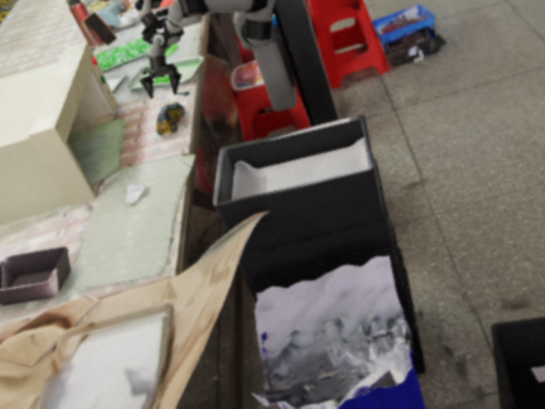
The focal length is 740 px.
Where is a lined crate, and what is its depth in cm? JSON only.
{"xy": [353, 317], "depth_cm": 188.8}
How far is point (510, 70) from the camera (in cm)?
397.1
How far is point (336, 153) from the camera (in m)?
2.26
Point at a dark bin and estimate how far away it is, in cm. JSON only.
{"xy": [44, 275], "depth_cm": 210.3}
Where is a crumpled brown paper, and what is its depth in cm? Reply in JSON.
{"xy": [44, 326], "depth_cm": 186.5}
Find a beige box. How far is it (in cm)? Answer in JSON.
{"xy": [27, 148], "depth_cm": 228.0}
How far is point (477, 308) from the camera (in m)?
2.61
